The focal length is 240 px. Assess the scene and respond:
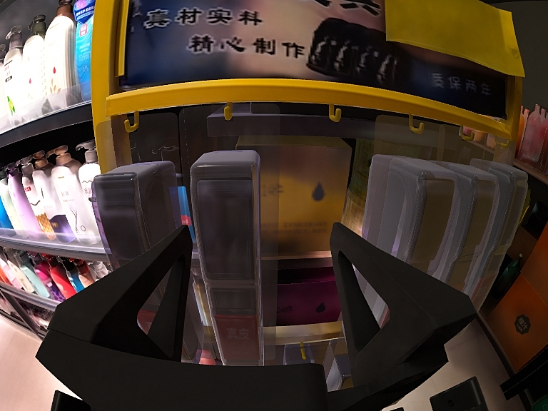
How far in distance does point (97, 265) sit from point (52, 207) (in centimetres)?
18.6

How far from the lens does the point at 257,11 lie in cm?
17.6

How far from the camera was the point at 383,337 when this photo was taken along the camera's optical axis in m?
0.064

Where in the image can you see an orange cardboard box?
(514, 317)

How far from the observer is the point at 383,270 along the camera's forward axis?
0.222 feet

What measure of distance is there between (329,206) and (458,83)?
27.8 centimetres

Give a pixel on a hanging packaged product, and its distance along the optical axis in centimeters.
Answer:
(210, 158), 16.0 centimeters

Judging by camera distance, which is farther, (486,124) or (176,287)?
(486,124)

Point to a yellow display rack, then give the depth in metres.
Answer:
(106, 91), 0.159 metres

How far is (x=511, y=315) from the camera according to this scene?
0.662 metres

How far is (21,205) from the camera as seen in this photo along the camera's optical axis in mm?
354

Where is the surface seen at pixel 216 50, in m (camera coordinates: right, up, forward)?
(-0.052, 0.142, 0.180)

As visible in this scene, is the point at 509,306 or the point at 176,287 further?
the point at 509,306

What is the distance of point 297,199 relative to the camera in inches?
14.92

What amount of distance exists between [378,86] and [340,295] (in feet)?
0.724

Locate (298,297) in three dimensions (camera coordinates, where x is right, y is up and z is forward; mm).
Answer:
(52, -192, 470)

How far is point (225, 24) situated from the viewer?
173mm

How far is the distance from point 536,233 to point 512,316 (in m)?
0.551

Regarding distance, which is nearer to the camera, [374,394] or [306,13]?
[374,394]

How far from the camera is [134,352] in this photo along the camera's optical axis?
2.06 inches
